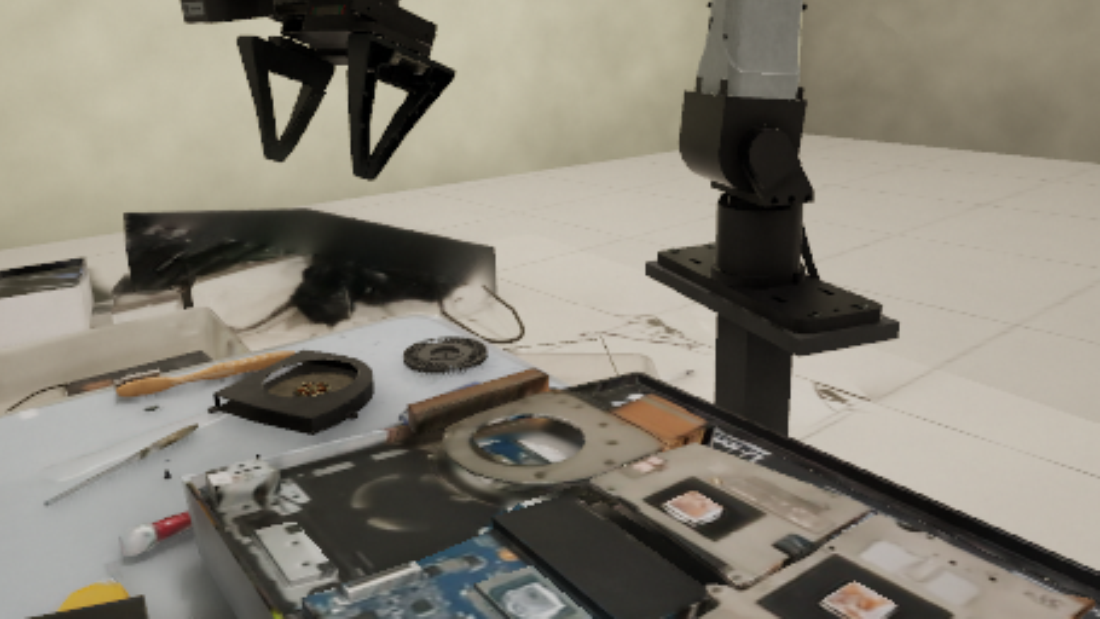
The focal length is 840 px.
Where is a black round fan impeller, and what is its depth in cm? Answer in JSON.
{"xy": [417, 354], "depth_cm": 58.7}
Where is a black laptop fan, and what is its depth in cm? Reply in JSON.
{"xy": [351, 388], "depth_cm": 52.3}
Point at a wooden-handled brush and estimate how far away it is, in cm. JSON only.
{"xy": [148, 383], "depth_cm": 55.2}
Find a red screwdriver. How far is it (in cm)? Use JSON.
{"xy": [155, 530], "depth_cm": 38.5}
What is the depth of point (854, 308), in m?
0.57
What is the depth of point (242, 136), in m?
2.40
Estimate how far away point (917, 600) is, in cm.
26.8
